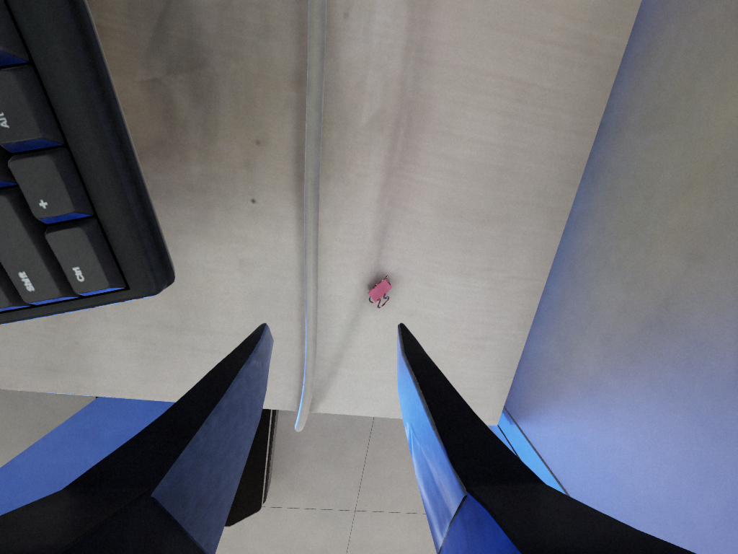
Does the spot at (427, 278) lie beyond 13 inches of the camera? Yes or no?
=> no
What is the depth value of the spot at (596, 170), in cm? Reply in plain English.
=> Along the camera's viewing axis, the spot at (596, 170) is 18.9 centimetres out.
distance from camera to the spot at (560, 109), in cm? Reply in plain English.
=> The z-distance from the camera to the spot at (560, 109) is 18.0 centimetres.
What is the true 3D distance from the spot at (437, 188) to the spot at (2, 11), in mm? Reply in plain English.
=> The segment joining the spot at (437, 188) and the spot at (2, 11) has a length of 183 millimetres.
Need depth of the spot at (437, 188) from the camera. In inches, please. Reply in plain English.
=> The spot at (437, 188) has a depth from the camera of 7.4 inches.
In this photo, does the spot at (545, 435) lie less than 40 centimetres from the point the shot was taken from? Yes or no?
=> yes
